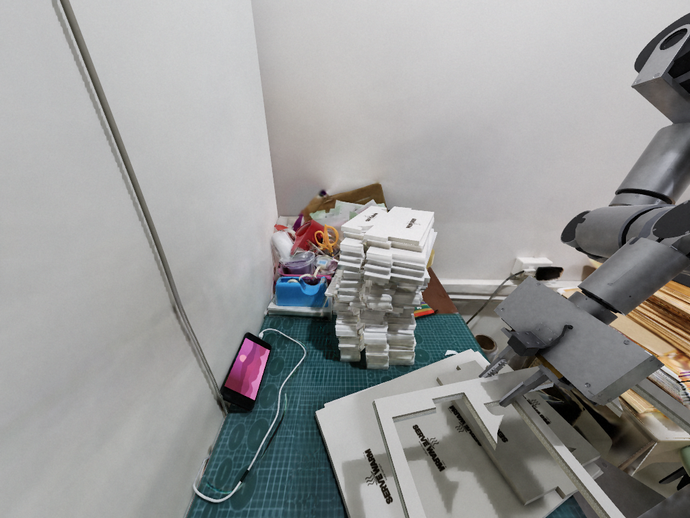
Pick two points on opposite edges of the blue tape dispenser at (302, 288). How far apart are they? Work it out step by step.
Real size ≈ 9.4 cm
Endpoints: (302, 306), (303, 275)
Size in the image = √((303 - 302)² + (306 - 275)²) = 31 px
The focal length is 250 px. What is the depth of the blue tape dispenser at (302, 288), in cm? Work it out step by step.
Depth = focal length × real size / size in the image = 250 × 9.4 / 31 = 75.8 cm
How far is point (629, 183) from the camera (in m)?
0.47
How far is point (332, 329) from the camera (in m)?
0.71
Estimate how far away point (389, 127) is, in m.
0.80
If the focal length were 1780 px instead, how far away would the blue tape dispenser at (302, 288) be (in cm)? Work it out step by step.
Depth = focal length × real size / size in the image = 1780 × 9.4 / 31 = 539.7 cm
